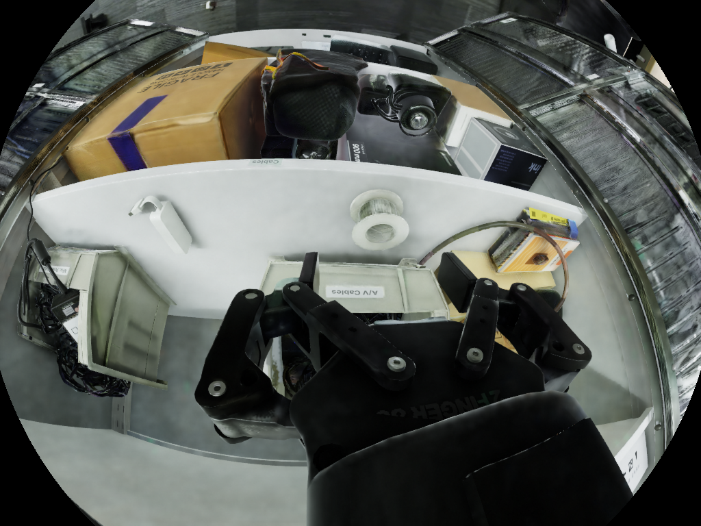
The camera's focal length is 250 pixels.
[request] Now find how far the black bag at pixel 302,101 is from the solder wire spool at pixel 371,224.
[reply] 234 mm
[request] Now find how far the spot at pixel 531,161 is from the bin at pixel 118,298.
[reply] 704 mm
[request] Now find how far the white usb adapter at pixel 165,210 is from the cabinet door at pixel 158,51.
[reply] 692 mm
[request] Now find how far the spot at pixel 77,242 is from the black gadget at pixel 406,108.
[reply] 605 mm
